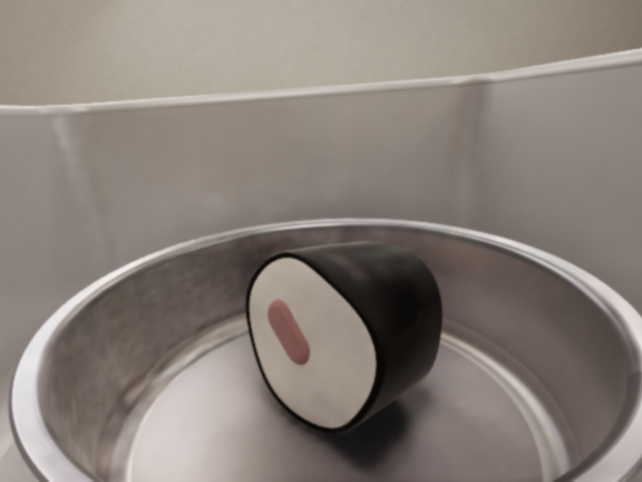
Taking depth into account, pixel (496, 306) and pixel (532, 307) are 1.0 cm apart.
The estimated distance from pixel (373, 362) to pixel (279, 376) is 2.5 cm.
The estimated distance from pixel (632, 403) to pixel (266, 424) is 6.0 cm.
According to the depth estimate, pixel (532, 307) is 8.7 cm from the camera.
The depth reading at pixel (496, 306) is 9.7 cm.
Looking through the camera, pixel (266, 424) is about 8.1 cm away.
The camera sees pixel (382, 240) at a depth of 11.6 cm.
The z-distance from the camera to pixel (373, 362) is 6.4 cm.
